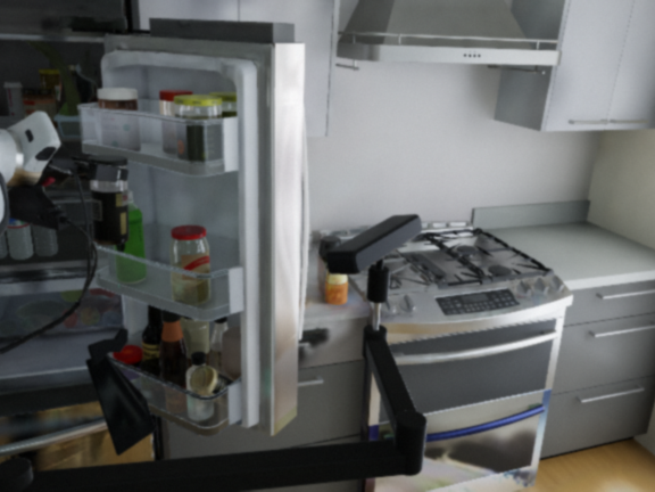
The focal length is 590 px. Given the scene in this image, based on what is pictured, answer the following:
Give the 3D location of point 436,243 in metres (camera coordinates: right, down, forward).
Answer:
(0.452, -0.012, 2.465)

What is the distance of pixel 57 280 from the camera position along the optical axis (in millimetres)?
1670

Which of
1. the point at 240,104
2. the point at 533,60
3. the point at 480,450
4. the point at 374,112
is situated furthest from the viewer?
the point at 374,112

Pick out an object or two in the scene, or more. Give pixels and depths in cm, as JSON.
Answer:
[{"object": "orange container", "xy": [339, 294], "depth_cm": 193.1}, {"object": "dark cylinder", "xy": [113, 212], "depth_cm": 111.4}]

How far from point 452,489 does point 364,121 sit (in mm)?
1485

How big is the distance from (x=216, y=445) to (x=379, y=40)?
4.720 feet

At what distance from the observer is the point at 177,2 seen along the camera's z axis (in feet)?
5.730

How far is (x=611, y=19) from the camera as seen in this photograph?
2.231 m

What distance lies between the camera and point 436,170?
2.603m

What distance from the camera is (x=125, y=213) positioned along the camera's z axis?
1.136 meters

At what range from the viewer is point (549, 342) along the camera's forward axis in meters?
2.195

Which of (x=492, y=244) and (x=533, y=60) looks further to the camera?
(x=492, y=244)

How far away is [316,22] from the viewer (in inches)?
74.49

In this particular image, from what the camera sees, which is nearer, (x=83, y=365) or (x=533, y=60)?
(x=83, y=365)

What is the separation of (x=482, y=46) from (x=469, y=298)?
87.4cm

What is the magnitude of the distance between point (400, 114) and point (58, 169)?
172.8cm

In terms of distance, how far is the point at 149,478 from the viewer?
0.591 metres

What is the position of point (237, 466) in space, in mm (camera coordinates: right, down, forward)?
(-92, 225, 611)
